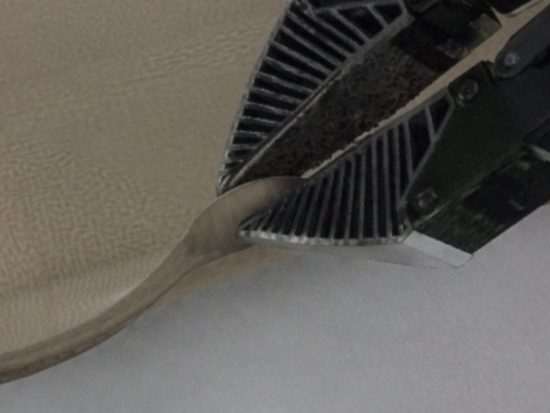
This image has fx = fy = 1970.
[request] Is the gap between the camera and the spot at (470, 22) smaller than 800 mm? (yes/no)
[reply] Yes.
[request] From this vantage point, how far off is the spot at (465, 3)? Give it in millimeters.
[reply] 449 mm.
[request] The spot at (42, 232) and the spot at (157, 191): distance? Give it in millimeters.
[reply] 36 mm.
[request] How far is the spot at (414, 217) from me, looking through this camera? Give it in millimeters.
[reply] 432 mm.
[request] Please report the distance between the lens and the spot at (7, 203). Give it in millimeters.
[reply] 582 mm.
